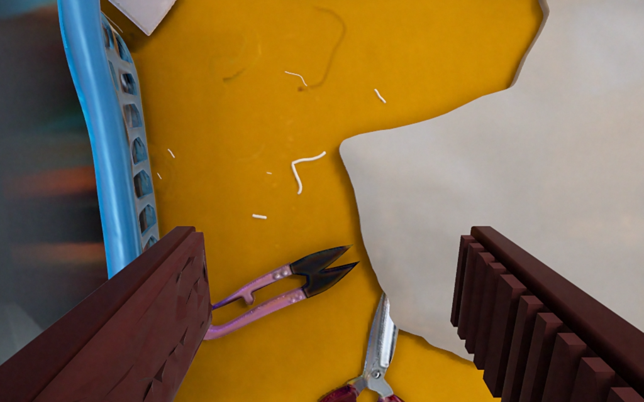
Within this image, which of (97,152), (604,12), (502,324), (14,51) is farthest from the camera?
(604,12)

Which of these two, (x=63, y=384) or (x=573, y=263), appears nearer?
(x=63, y=384)

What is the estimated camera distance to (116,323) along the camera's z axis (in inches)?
1.66

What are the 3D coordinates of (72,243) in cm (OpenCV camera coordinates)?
(-12.2, 2.1, 17.1)

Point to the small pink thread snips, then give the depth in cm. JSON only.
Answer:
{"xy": [314, 263], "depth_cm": 22.2}

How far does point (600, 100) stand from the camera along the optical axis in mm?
211

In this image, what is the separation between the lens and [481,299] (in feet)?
0.20

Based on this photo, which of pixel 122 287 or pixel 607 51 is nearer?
pixel 122 287

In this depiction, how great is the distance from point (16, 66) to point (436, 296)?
25.6cm

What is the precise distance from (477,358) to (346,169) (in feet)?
0.53

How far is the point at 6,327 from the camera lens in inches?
6.98

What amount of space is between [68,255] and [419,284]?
194 mm

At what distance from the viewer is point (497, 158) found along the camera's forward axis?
0.706 ft

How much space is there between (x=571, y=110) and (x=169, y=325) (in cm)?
24.4

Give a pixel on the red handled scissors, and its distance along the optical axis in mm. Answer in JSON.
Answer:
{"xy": [372, 375], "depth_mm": 228}

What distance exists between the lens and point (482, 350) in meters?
0.06

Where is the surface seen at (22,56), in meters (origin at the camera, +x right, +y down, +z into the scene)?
(-0.142, -0.068, 0.166)

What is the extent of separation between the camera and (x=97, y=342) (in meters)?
0.04

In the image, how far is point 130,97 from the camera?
0.640 feet
